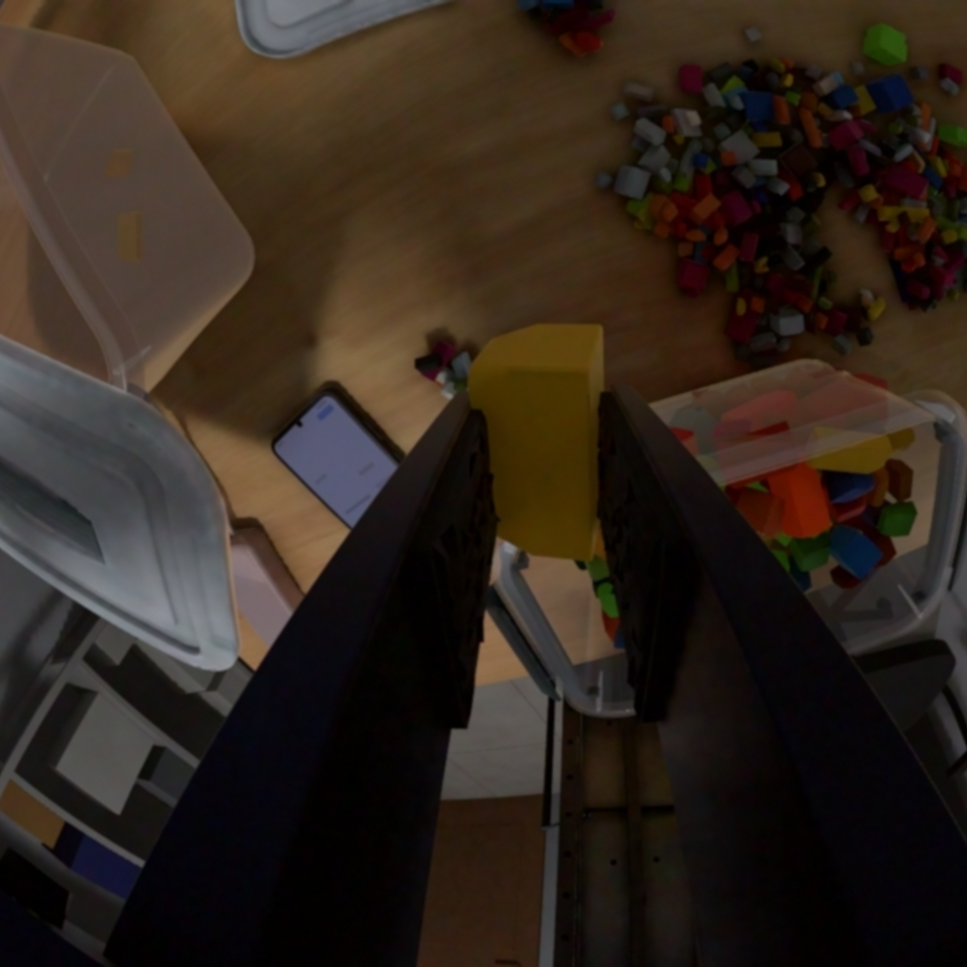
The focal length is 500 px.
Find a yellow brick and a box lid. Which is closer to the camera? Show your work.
Yellow brick: at (553, 394), depth ≈ 7.3 cm
Box lid: at (175, 572), depth ≈ 20.1 cm
Depths: 7.3 < 20.1
Answer: yellow brick
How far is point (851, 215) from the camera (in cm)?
23.4
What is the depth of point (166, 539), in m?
0.186
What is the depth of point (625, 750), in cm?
44.1
